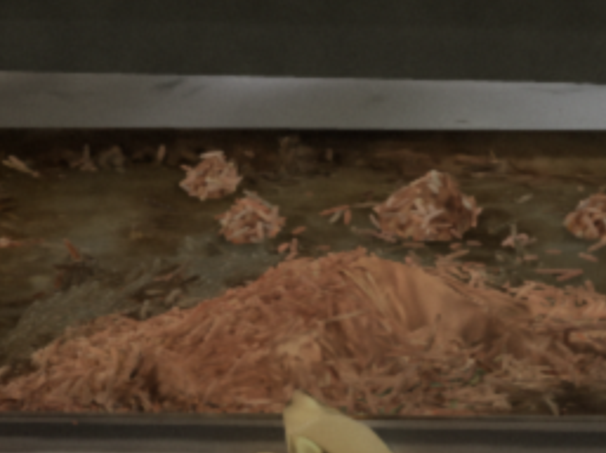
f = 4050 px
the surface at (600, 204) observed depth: 2.4 metres
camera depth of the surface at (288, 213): 2.4 metres
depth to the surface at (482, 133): 2.5 metres
